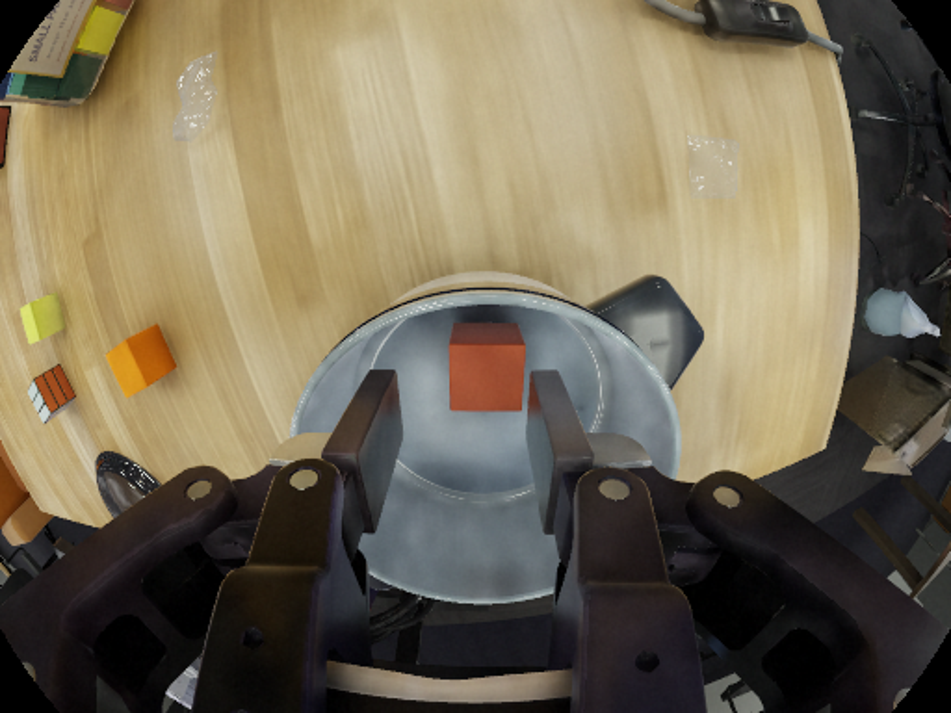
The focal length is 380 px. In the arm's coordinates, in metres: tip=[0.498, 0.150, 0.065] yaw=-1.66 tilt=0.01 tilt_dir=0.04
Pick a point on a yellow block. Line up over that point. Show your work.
Yellow block: pixel (51, 314)
Where the gripper would land: (466, 365)
Gap right in the image ≈ -0.280 m
Gap up in the image ≈ 0.026 m
Image right, in the arm's axes = (cos(yaw), sin(yaw)) = (cos(-1.66), sin(-1.66)) = (-0.089, -0.996)
Image up, in the arm's axes = (-sin(yaw), cos(yaw)) = (0.996, -0.089)
Move = gap right · image right + gap up · image up = -0.280 · (-0.089, -0.996) + 0.026 · (0.996, -0.089) = (0.051, 0.277) m
Target = tip + move = (0.498, 0.150) + (0.051, 0.277) = (0.549, 0.427) m
Length of the move = √(0.051² + 0.277²) = 0.282 m
Lined up already (within 0.02 m)? 0.282 ≥ 0.02, so no
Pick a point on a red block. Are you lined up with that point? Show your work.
Red block: pixel (496, 355)
Where the gripper would land: (466, 365)
Gap right in the image ≈ 0.010 m
Gap up in the image ≈ 0.003 m
Image right, in the arm's axes = (cos(yaw), sin(yaw)) = (cos(-1.66), sin(-1.66)) = (-0.089, -0.996)
Image up, in the arm's axes = (-sin(yaw), cos(yaw)) = (0.996, -0.089)
Move = gap right · image right + gap up · image up = 0.010 · (-0.089, -0.996) + 0.003 · (0.996, -0.089) = (0.002, -0.010) m
Target = tip + move = (0.498, 0.150) + (0.002, -0.010) = (0.500, 0.140) m
Length of the move = √(0.002² + (-0.010)²) = 0.010 m
Lined up (within 0.02 m)? 0.010 < 0.02, so yes
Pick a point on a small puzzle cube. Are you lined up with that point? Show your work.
Small puzzle cube: pixel (51, 400)
Where the gripper would land: (466, 365)
Gap right in the image ≈ -0.301 m
Gap up in the image ≈ -0.033 m
Image right, in the arm's axes = (cos(yaw), sin(yaw)) = (cos(-1.66), sin(-1.66)) = (-0.089, -0.996)
Image up, in the arm's axes = (-sin(yaw), cos(yaw)) = (0.996, -0.089)
Move = gap right · image right + gap up · image up = -0.301 · (-0.089, -0.996) + (-0.033) · (0.996, -0.089) = (-0.006, 0.303) m
Target = tip + move = (0.498, 0.150) + (-0.006, 0.303) = (0.492, 0.453) m
Length of the move = √((-0.006)² + 0.303²) = 0.303 m
Lined up (within 0.02 m)? 0.303 ≥ 0.02, so no
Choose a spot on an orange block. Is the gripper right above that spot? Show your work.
Orange block: pixel (147, 346)
Where the gripper would land: (466, 365)
Gap right in the image ≈ -0.162 m
Gap up in the image ≈ 0.003 m
Image right, in the arm's axes = (cos(yaw), sin(yaw)) = (cos(-1.66), sin(-1.66)) = (-0.089, -0.996)
Image up, in the arm's axes = (-sin(yaw), cos(yaw)) = (0.996, -0.089)
Move = gap right · image right + gap up · image up = -0.162 · (-0.089, -0.996) + 0.003 · (0.996, -0.089) = (0.017, 0.161) m
Target = tip + move = (0.498, 0.150) + (0.017, 0.161) = (0.515, 0.311) m
Length of the move = √(0.017² + 0.161²) = 0.162 m
Lined up (within 0.02 m)? 0.162 ≥ 0.02, so no
